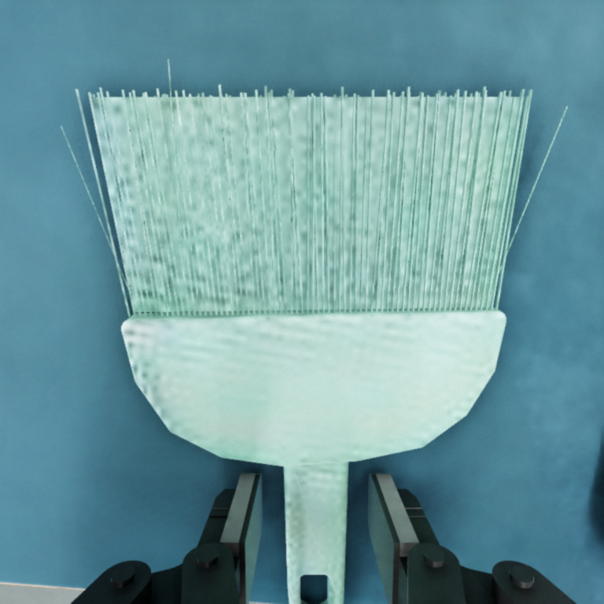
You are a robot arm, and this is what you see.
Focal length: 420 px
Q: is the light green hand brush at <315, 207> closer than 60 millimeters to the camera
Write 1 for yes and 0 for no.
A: 0
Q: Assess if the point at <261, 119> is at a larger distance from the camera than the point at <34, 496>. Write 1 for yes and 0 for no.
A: 0
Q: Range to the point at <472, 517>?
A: 156 millimeters
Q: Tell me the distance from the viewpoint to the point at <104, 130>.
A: 113 millimeters
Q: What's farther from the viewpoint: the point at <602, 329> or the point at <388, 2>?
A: The point at <602, 329>
